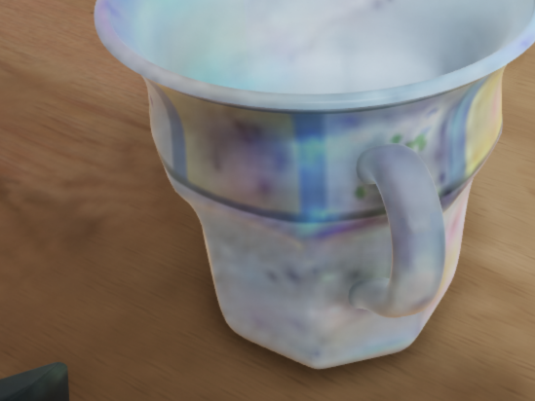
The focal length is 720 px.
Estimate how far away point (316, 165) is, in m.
0.122
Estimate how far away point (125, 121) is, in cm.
25.2
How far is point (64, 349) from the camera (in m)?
0.177
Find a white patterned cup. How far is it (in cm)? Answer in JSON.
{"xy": [333, 78], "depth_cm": 18.4}
